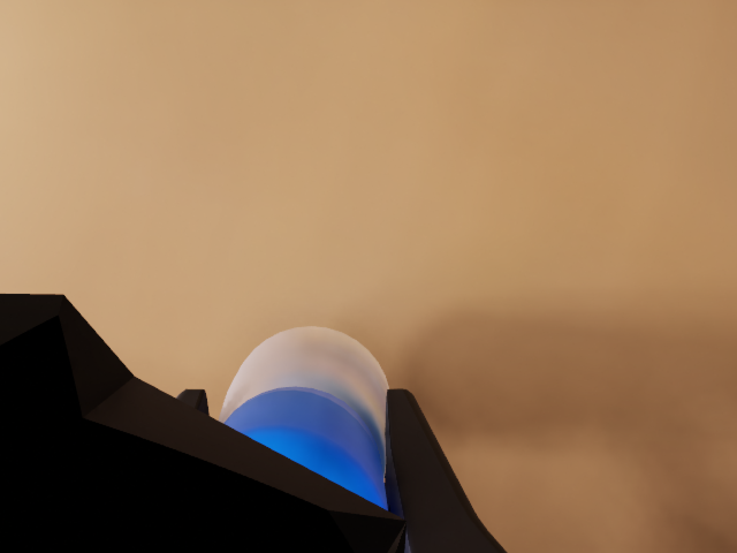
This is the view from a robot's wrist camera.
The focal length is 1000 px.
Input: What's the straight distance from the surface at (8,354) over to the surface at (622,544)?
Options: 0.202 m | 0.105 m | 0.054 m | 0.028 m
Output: 0.202 m
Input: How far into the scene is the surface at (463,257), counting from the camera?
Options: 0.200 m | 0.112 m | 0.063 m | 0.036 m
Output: 0.200 m
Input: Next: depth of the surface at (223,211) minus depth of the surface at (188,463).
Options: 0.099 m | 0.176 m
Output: 0.176 m
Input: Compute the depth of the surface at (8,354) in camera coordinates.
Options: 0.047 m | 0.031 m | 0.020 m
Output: 0.020 m
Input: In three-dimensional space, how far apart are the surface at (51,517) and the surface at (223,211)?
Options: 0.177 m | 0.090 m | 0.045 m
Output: 0.177 m
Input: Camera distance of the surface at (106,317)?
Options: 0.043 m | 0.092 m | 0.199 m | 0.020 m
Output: 0.199 m
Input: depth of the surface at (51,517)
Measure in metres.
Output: 0.023 m
